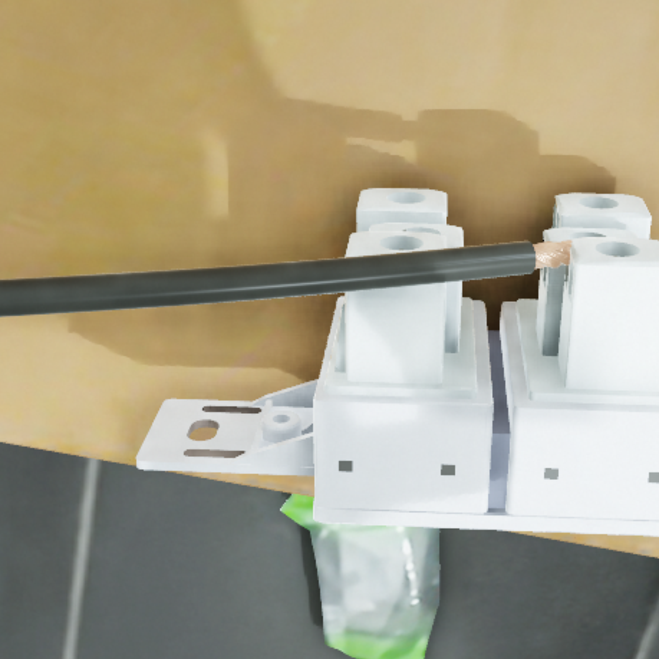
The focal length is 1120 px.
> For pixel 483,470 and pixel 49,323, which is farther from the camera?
pixel 49,323
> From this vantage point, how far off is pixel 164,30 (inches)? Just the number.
6.2
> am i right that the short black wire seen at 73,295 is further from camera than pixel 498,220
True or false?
false
